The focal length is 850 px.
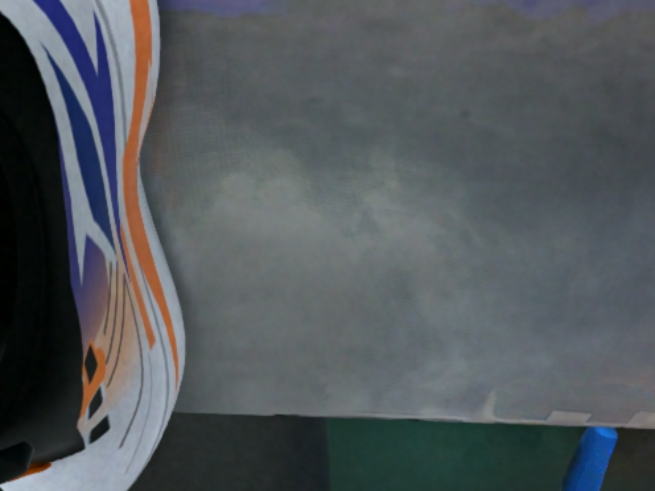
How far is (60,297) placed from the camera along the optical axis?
0.201 metres

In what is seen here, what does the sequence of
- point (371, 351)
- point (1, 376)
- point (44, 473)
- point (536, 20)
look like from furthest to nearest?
1. point (371, 351)
2. point (44, 473)
3. point (536, 20)
4. point (1, 376)

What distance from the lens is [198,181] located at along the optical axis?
0.314 m

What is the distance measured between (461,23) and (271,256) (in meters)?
0.117

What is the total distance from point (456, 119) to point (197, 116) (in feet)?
0.300

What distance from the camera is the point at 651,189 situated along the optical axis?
322 mm

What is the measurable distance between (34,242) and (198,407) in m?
0.210

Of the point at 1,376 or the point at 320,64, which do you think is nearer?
the point at 1,376

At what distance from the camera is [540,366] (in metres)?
0.377

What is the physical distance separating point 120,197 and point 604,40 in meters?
0.166

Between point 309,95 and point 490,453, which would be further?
point 490,453

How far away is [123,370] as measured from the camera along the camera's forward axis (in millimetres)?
278

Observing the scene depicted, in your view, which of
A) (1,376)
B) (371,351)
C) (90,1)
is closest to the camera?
(1,376)

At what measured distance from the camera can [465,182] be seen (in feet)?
1.041

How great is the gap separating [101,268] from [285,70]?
0.325 ft

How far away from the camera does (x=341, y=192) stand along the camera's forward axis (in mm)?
320

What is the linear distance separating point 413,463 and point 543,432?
243 millimetres

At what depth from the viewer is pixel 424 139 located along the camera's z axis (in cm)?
30.6

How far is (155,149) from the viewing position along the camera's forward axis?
0.305m

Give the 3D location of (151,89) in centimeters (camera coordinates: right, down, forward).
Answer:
(-5.5, -4.9, 26.2)

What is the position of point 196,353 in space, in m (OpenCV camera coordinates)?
(-0.057, 0.047, 0.366)

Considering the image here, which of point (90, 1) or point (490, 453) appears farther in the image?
point (490, 453)

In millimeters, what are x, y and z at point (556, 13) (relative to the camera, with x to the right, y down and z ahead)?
(74, -75, 278)
